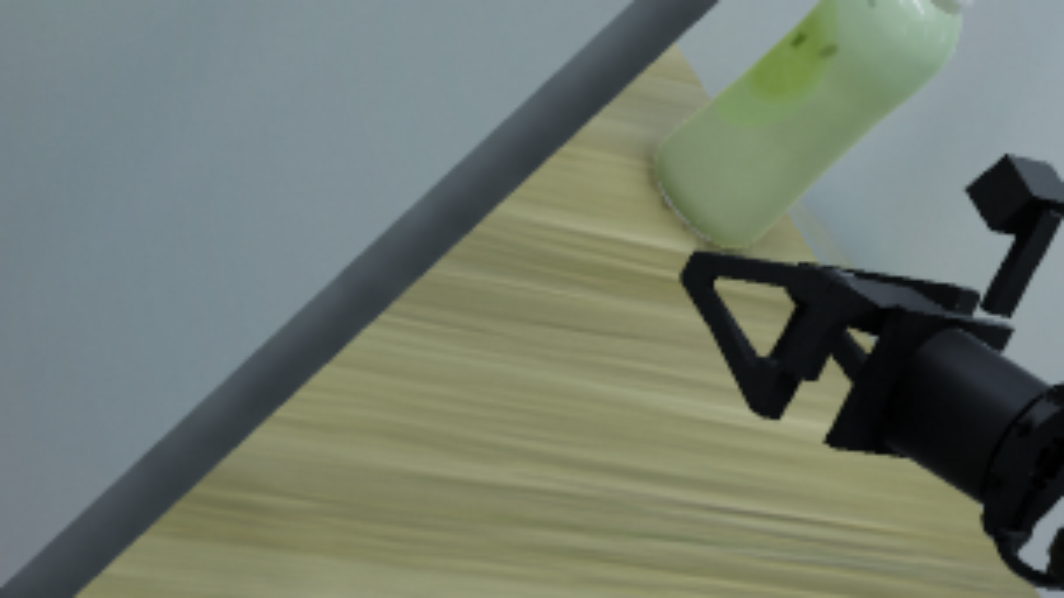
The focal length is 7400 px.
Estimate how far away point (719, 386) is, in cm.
367.7
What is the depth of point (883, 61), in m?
3.747
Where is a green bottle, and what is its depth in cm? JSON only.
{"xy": [747, 169], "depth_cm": 377.4}
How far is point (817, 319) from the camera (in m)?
3.014
